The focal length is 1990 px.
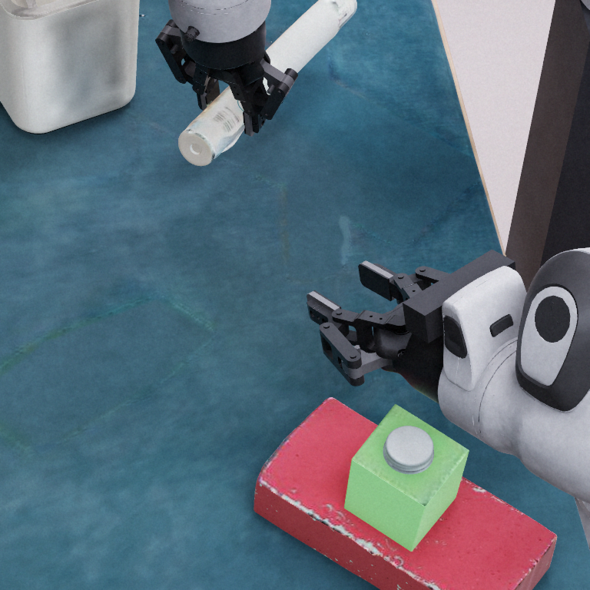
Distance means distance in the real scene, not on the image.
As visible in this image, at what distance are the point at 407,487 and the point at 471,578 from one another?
0.099 m

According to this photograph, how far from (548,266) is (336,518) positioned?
13.73 inches

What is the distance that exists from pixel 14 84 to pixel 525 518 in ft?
2.173

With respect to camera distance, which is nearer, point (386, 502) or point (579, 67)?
point (386, 502)

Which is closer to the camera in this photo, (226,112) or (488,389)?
(488,389)

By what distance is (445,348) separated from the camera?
146.7 cm

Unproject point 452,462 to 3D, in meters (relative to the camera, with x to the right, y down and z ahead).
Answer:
(0.127, 0.134, 1.599)

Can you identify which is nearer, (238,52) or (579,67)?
(238,52)

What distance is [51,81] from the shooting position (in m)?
1.921

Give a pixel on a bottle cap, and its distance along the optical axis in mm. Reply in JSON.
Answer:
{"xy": [412, 453], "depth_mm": 1587}

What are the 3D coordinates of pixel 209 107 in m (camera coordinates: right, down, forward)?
(-0.079, -0.172, 1.828)

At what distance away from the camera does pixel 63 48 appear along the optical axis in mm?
1896

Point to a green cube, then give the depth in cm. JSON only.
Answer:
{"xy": [381, 488], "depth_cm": 159.3}

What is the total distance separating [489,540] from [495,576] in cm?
3.4

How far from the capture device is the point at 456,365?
1462 millimetres

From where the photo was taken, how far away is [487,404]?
1447mm

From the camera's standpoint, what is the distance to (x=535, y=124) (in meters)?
2.384

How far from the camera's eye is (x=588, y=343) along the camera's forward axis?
136.4 cm

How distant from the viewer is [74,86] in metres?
1.943
